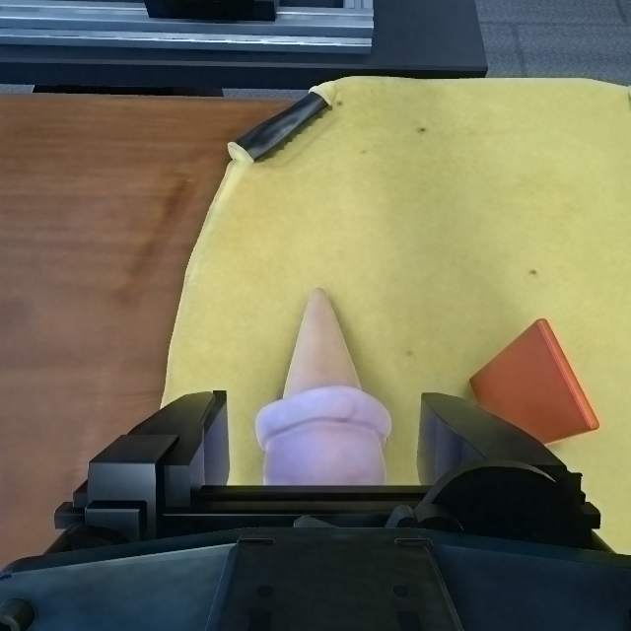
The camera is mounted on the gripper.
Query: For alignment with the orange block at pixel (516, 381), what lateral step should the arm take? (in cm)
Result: right by 5.6 centimeters
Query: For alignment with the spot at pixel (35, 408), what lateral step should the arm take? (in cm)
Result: left by 10.5 centimeters
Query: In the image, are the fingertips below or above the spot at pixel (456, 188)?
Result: below
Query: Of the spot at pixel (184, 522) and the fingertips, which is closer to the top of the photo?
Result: the fingertips
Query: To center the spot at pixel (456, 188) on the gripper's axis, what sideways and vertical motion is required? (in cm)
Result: right by 6.1 centimeters / up by 8.2 centimeters
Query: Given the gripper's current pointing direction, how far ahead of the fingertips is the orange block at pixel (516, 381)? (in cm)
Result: 0.5 centimeters
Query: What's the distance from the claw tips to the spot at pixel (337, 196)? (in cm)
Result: 11.4 centimeters
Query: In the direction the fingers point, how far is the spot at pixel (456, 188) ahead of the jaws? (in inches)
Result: 3.4 inches
